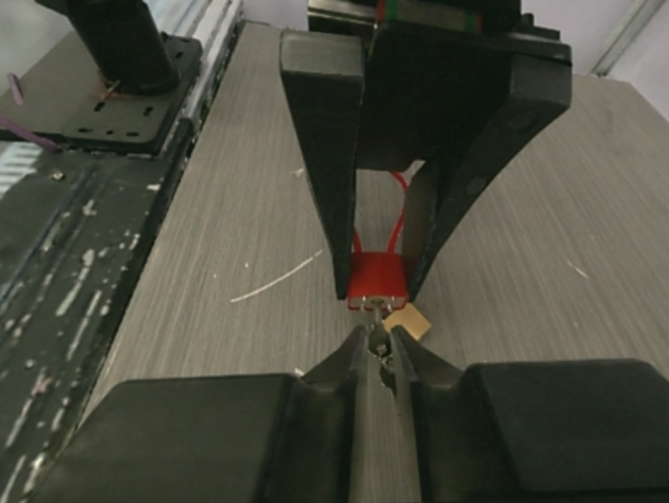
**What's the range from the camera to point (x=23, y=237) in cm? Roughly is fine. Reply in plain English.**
Approximately 24cm.

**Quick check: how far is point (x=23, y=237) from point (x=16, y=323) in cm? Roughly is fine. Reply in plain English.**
I get 7cm.

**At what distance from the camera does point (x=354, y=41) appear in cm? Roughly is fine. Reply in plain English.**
Around 7cm.

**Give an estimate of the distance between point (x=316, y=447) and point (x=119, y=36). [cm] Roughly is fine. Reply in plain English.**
About 36cm, straight-line.

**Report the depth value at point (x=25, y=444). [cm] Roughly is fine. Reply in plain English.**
It's roughly 17cm from the lens.

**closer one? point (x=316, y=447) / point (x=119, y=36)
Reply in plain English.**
point (x=316, y=447)

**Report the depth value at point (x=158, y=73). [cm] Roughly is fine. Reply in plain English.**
Point (x=158, y=73) sits about 31cm away.

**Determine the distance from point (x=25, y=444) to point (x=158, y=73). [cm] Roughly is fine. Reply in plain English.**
Looks like 31cm.

